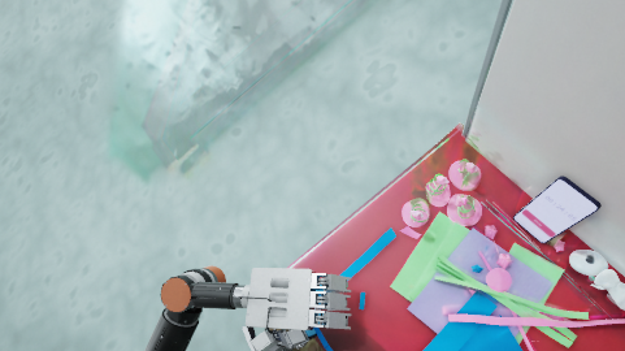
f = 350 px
- the pink paper strip at <508, 321> z distance from camera: 24.3 inches
- measured distance the purple paper sheet at <469, 254> to the pink paper strip at <508, 321>: 5.3 inches
- range to the purple paper sheet at <469, 254>: 26.8 inches
- point <415, 174> ↔ point <495, 211> distance: 6.9 inches
- measured depth of point <487, 53>: 20.4 inches
